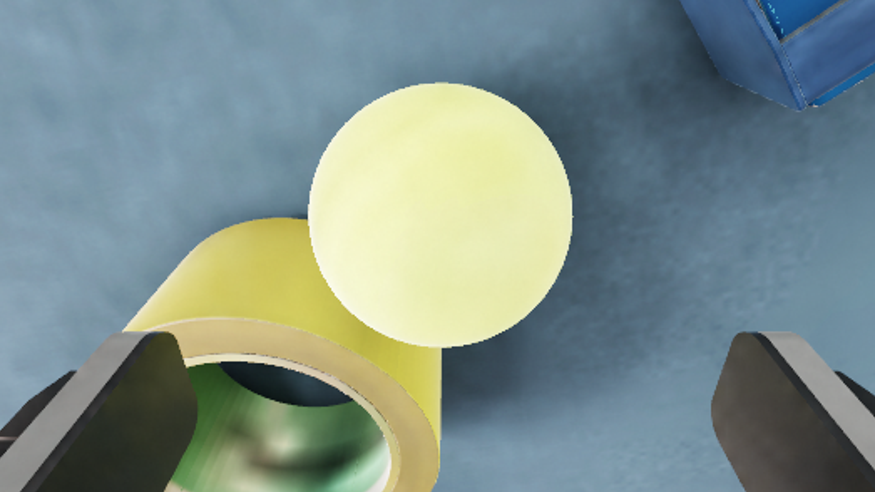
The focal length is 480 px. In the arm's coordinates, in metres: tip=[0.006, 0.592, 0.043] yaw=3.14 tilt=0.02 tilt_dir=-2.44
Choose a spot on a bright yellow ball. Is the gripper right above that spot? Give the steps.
Bright yellow ball: at (447, 233)
Spot straight below the gripper: (453, 294)
Gap right in the picture ≈ -0.001 m
Gap up in the picture ≈ 0.013 m
Picture right, in the arm's axes = (cos(yaw), sin(yaw)) = (cos(3.14), sin(3.14)) = (-1.000, 0.002)
Picture up, in the arm's axes = (-sin(yaw), cos(yaw)) = (-0.002, -1.000)
Move = gap right · picture right + gap up · picture up = -0.001 · (-1.000, 0.002) + 0.013 · (-0.002, -1.000) = (0.001, -0.013) m
Goal = tip + move = (0.006, 0.592) + (0.001, -0.013) = (0.007, 0.579) m
Distance to move = √(0.001² + (-0.013)²) = 0.013 m
Lined up (within 0.02 m)? 0.013 < 0.02, so yes
